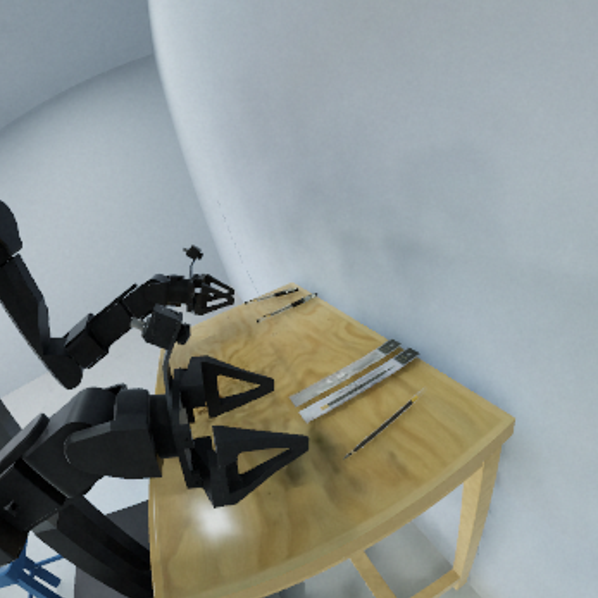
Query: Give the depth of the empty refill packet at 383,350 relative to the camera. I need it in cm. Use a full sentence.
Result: The distance between the lens and the empty refill packet at 383,350 is 43 cm.
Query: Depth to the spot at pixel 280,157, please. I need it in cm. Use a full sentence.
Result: The image puts the spot at pixel 280,157 at a depth of 57 cm.
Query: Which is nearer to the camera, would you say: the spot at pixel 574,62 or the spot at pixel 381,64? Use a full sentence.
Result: In the depth comparison of the spot at pixel 574,62 and the spot at pixel 381,64, the closer one is the spot at pixel 574,62.
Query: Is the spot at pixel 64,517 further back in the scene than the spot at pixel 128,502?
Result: no
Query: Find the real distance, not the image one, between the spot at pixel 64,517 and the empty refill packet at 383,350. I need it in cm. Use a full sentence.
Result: The vector from the spot at pixel 64,517 to the empty refill packet at 383,350 has a length of 71 cm.
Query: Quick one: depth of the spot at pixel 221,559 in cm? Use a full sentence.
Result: The image puts the spot at pixel 221,559 at a depth of 21 cm.
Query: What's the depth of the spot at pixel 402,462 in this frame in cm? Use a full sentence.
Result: The camera is separated from the spot at pixel 402,462 by 26 cm.
